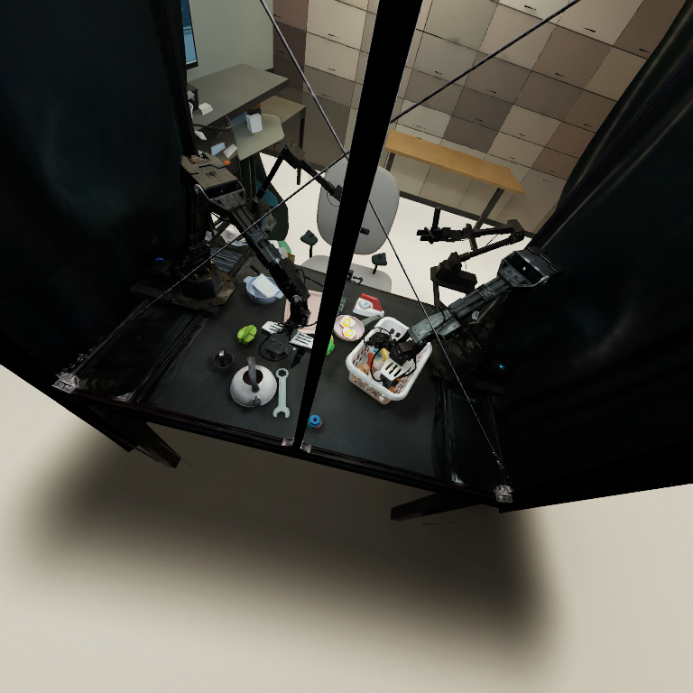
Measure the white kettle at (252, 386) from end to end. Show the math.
Actual size ≈ 12.0 cm
Endpoints: (240, 404), (266, 368)
Size in the image = √((266 - 240)² + (404 - 368)²) = 44 px
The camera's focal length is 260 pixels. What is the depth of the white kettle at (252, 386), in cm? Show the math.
Distance = focal length · actual size / size in the image = 260 · 12.0 / 44 = 70.9 cm
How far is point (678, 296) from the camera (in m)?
0.492
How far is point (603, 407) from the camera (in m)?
0.558
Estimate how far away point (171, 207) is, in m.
0.887
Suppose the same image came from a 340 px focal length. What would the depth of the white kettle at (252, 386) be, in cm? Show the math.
Distance = focal length · actual size / size in the image = 340 · 12.0 / 44 = 92.7 cm
